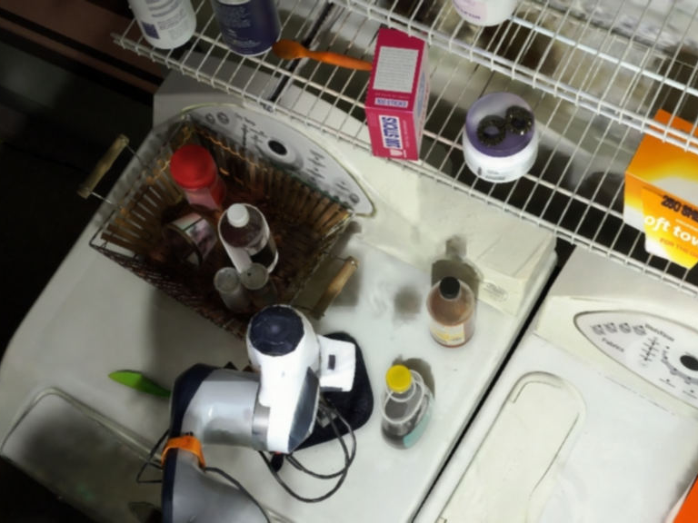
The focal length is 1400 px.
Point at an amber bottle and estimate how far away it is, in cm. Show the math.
Position in the image: (461, 327)
Endpoints: (428, 316), (474, 312)
Span in the image = √((474 − 428)² + (316 − 312)²) = 46 px
Physical span ≈ 6.7 cm
Distance from the camera = focal length × physical span / span in the image = 1400 × 6.7 / 46 = 203.9 cm
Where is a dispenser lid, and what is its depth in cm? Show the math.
Position in the image: (524, 452)
Endpoints: (481, 442), (542, 477)
Span in the image = √((542 − 481)² + (477 − 442)²) = 70 px
Physical span ≈ 10.1 cm
Distance from the camera = focal length × physical span / span in the image = 1400 × 10.1 / 70 = 202.0 cm
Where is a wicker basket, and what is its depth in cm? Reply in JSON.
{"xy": [239, 316], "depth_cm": 215.0}
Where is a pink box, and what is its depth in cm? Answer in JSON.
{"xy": [402, 93], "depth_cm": 176.2}
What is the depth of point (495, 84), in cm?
229.8
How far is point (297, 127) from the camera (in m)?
2.10
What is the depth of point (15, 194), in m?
3.27
